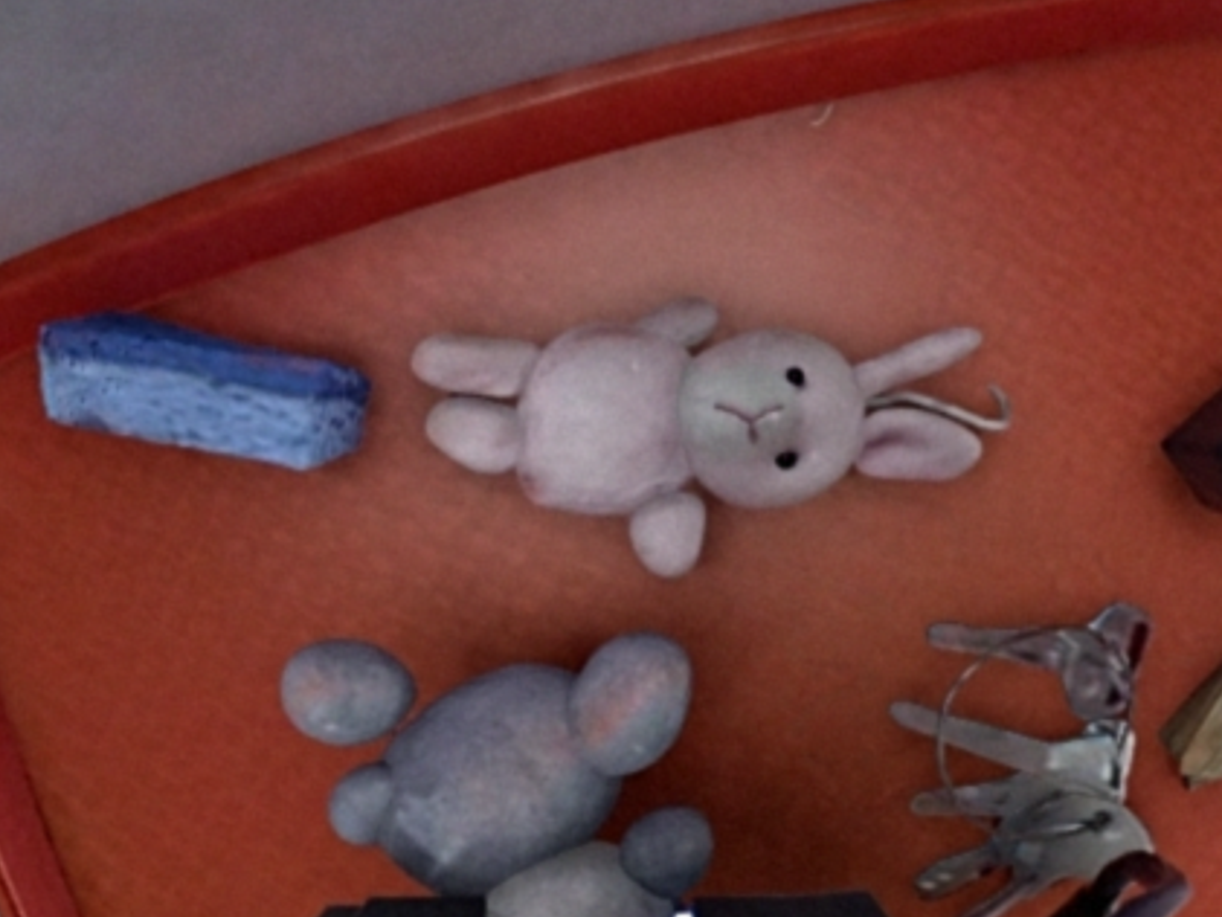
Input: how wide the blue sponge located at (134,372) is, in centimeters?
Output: About 2.2cm, judging by the image.
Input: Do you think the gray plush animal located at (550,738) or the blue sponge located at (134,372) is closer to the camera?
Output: The gray plush animal is nearer.
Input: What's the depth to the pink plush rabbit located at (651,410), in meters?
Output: Approximately 0.200m.
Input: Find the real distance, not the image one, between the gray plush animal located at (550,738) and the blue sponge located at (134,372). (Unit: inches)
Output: Best guess: 4.5in.
